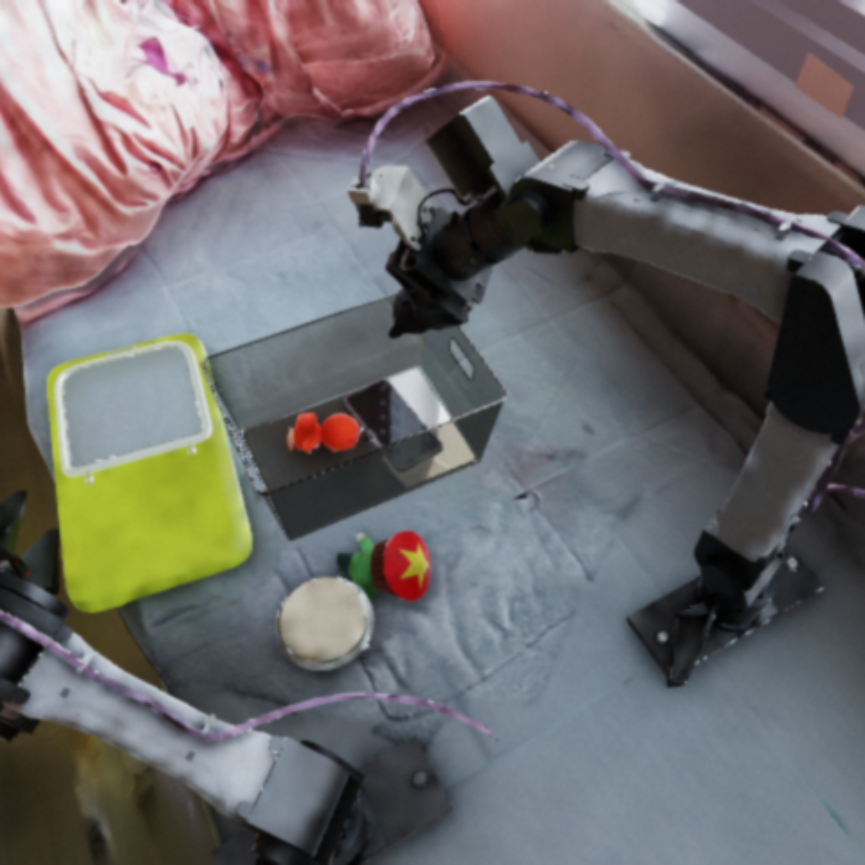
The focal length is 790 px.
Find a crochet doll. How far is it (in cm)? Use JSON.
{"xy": [382, 573], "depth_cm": 84.6}
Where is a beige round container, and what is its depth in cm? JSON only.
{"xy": [328, 608], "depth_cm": 82.9}
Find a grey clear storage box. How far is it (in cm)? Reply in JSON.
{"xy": [276, 386], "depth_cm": 98.1}
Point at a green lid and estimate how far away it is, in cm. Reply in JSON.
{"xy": [132, 487], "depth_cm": 93.2}
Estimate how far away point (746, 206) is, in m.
0.535
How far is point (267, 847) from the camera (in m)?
0.605
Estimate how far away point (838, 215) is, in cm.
52.5
